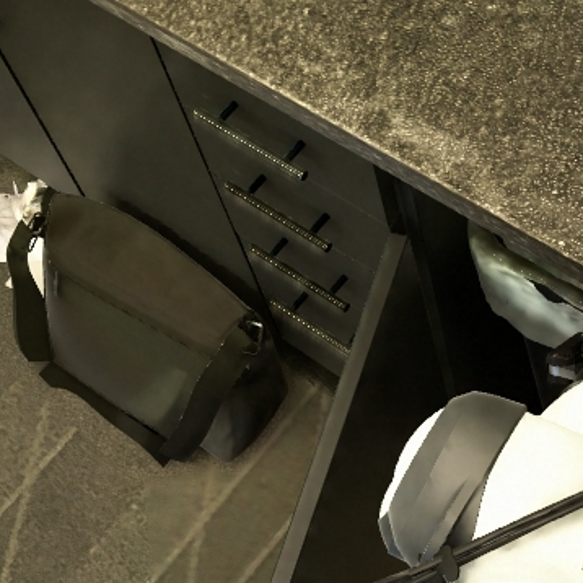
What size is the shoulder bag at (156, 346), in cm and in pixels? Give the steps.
Real size ≈ 47.2 cm
Opposite edges: (10, 241), (266, 426)
Size in pixels = sqrt((266 - 10)^2 + (426 - 241)^2) = 316 px
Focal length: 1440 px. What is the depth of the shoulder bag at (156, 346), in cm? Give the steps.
Depth = focal length * real size / size in pixels = 1440 * 47.2 / 316 = 215.1 cm
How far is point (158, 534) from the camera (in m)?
2.15
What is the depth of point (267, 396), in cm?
215.9
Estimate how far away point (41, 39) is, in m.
1.82
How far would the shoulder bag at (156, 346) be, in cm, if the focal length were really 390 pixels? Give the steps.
Depth = focal length * real size / size in pixels = 390 * 47.2 / 316 = 58.3 cm
